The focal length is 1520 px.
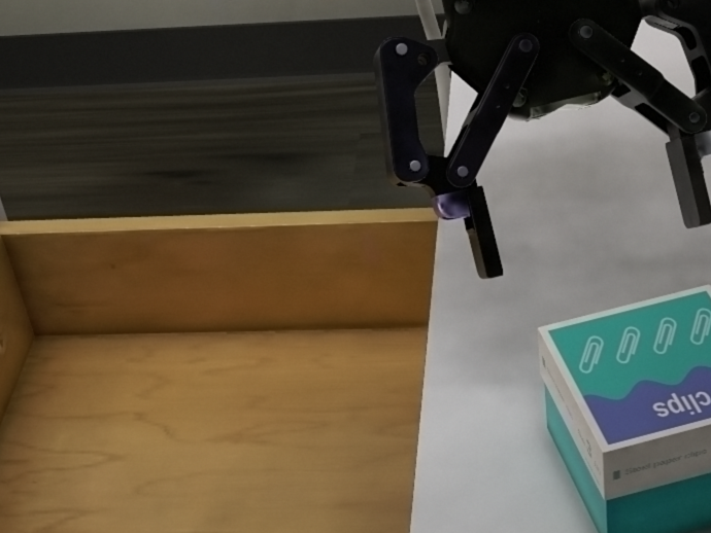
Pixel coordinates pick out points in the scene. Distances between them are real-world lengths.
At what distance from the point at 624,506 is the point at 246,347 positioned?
0.405 metres

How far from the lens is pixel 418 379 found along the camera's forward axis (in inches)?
35.10

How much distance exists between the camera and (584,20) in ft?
2.016

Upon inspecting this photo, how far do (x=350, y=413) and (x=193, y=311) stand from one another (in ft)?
0.418

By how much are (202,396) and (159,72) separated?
1.680 metres

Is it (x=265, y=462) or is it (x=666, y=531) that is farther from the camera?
(x=265, y=462)

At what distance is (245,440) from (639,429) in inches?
14.30

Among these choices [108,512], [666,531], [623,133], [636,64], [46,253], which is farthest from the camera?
[46,253]

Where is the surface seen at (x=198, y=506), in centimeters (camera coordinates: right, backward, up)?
(-8.6, -83.5, -13.2)

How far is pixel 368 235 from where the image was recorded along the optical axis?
883 mm

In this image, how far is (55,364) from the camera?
94.0 centimetres

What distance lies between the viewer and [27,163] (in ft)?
7.862

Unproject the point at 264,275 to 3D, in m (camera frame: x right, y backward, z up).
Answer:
(-0.055, -0.911, -0.005)

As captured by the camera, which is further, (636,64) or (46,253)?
(46,253)

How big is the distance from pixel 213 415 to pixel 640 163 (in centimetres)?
29.3

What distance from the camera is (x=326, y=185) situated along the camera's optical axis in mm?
2256

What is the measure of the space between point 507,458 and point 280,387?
0.298m

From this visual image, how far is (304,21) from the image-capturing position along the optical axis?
2.430 m

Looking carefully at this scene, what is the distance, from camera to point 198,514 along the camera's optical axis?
830mm

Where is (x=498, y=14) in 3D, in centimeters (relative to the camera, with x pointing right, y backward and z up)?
(5.8, -61.8, 10.3)

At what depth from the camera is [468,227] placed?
25.02 inches

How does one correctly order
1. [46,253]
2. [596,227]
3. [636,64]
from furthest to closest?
[46,253] → [596,227] → [636,64]

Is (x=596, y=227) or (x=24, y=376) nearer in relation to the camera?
(x=596, y=227)
